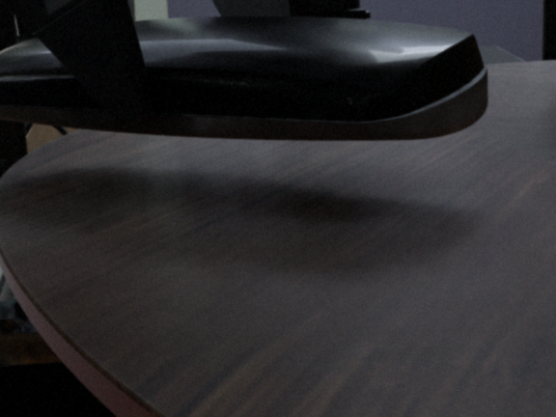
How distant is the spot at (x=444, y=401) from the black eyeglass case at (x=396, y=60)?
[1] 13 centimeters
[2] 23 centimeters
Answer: [1] 13 centimeters
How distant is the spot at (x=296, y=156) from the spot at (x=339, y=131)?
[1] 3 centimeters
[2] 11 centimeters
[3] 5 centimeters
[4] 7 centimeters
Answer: [2] 11 centimeters
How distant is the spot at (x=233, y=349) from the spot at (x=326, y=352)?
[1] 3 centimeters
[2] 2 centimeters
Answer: [2] 2 centimeters
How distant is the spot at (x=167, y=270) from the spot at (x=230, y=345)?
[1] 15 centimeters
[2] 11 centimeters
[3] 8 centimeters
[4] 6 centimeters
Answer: [4] 6 centimeters
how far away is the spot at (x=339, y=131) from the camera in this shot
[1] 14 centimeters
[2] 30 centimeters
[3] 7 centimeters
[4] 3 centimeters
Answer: [2] 30 centimeters
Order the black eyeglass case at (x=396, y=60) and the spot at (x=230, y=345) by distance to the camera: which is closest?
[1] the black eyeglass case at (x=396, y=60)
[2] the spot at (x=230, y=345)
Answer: [2] the spot at (x=230, y=345)
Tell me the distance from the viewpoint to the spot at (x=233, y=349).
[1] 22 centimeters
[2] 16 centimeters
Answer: [1] 22 centimeters
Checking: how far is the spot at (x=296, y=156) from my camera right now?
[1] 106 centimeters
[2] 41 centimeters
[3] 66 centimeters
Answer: [2] 41 centimeters
